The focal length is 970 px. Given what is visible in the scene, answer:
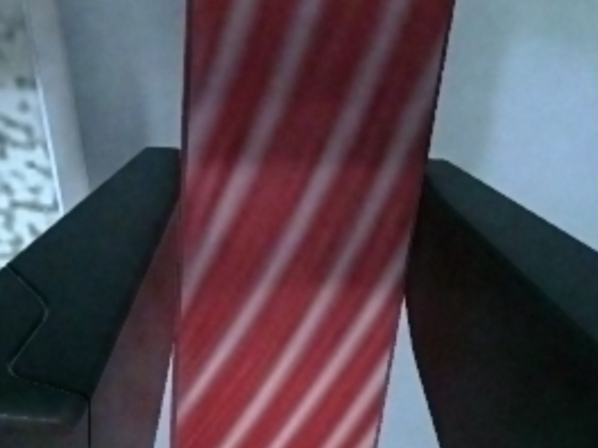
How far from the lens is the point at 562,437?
0.240 ft

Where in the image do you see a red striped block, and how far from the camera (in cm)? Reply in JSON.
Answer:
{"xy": [268, 229], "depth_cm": 10.2}

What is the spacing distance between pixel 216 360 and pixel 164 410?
0.241 feet

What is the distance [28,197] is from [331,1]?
0.189ft

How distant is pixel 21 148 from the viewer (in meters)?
0.124

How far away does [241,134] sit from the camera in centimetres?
9.5

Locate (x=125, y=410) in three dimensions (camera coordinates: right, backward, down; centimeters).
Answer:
(-1.3, -7.2, 1.4)

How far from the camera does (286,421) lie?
0.116 m

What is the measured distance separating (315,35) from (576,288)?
33 mm

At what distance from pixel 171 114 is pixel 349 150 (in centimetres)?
5.7

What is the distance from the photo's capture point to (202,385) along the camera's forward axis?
0.367ft

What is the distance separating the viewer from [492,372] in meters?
0.084

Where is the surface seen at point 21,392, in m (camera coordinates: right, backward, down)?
(-0.016, -0.057, 0.010)

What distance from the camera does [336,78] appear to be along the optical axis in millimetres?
93

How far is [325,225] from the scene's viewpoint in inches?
4.01
